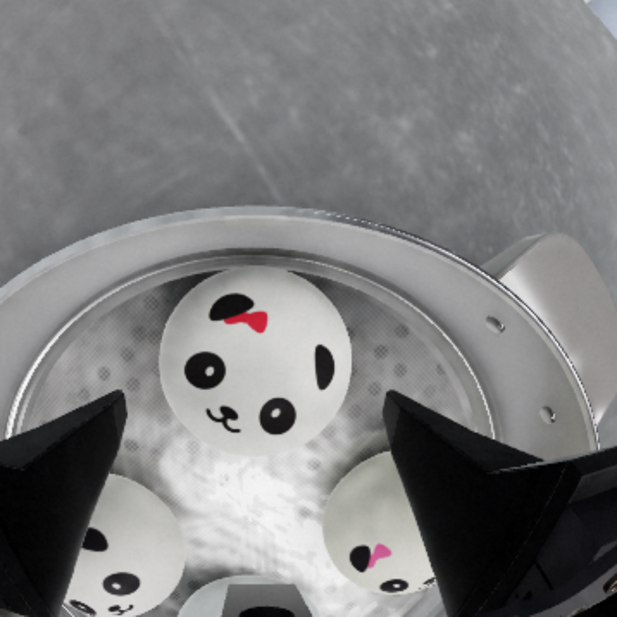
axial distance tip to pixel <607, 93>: 9.7cm.
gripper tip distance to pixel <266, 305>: 3.3cm.
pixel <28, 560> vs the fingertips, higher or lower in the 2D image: Lower.
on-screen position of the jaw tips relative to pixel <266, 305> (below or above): Below.
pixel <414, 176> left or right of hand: Right.
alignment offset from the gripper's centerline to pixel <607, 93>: 24.2cm to the right; 15.0cm up.
